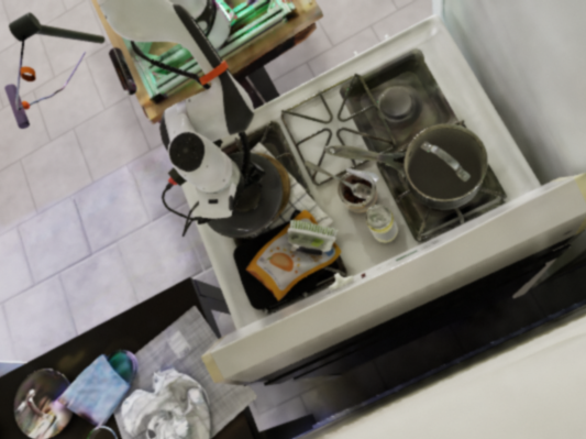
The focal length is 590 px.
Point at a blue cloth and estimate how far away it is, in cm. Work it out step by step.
Pixel: (97, 397)
Endpoints: (78, 415), (115, 372)
Size in the image = sqrt((115 - 78)**2 + (415 - 372)**2) = 57 px
Actual size ~ 15.4 cm
Distance = focal length * actual size / size in the image = 590 * 15.4 / 57 = 159.4 cm
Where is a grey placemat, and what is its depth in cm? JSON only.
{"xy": [187, 360], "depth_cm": 157.2}
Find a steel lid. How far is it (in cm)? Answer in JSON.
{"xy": [51, 414], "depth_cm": 161.9}
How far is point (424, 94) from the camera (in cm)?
142.3
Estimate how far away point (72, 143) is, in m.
2.740
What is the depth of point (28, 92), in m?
2.875
